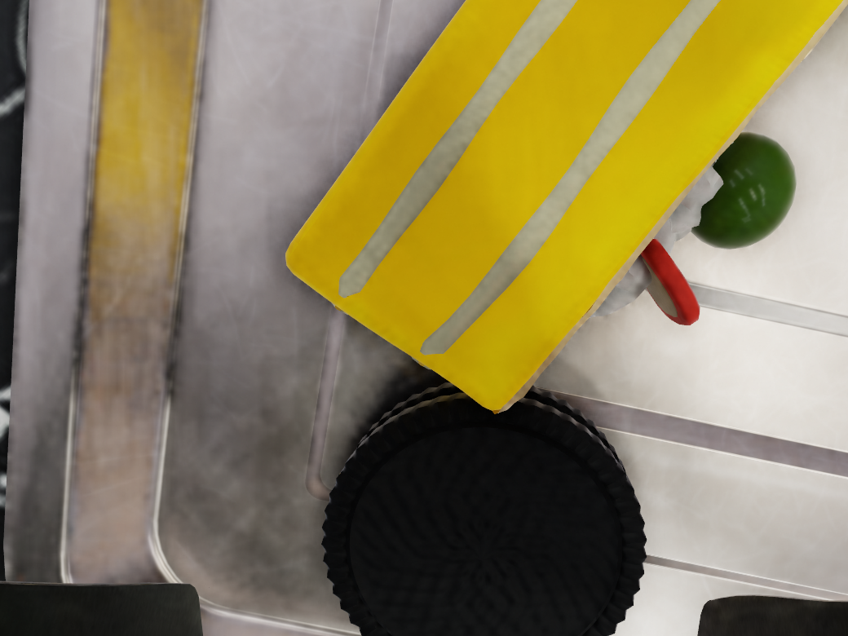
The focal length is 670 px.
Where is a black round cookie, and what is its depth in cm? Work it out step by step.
Pixel: (521, 544)
Edge pixels: (323, 530), (645, 542)
Size in the image = √((645 − 323)² + (542 − 530)²) = 322 px
Real size ≈ 4.7 cm
Distance from the camera = focal length × real size ÷ size in the image = 670 × 4.7 ÷ 322 = 9.8 cm
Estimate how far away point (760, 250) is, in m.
0.102
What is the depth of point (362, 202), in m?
0.073
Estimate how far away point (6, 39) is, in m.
0.098
